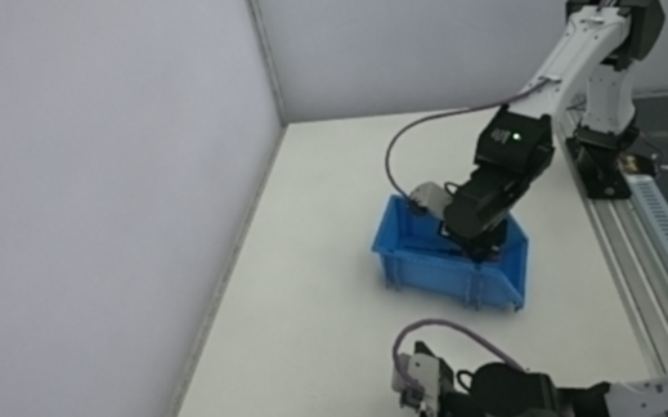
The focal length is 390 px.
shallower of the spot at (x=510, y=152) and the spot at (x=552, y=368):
The spot at (x=510, y=152)
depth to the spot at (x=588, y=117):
85 cm
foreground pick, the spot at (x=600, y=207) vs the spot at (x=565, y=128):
The spot at (x=600, y=207)
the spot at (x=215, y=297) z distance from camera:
86 cm
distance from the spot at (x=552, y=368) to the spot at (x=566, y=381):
2 cm
